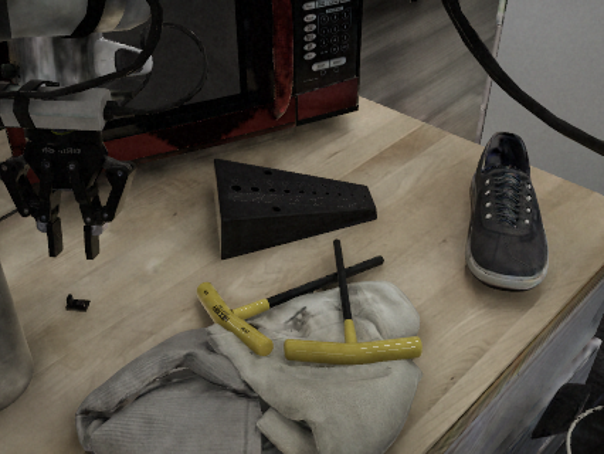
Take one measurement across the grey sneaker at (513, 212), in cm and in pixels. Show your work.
Actual size: about 8.2 cm
Edges: (470, 212), (540, 212)
Size in the image = 540 - 470 = 70 px
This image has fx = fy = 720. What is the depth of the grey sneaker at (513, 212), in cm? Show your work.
Depth = focal length * actual size / size in the image = 720 * 8.2 / 70 = 84.3 cm
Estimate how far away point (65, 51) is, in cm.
63.2
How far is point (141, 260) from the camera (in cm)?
83.2
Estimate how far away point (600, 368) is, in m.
1.76
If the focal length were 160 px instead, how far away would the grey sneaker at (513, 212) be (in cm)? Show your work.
Depth = focal length * actual size / size in the image = 160 * 8.2 / 70 = 18.7 cm
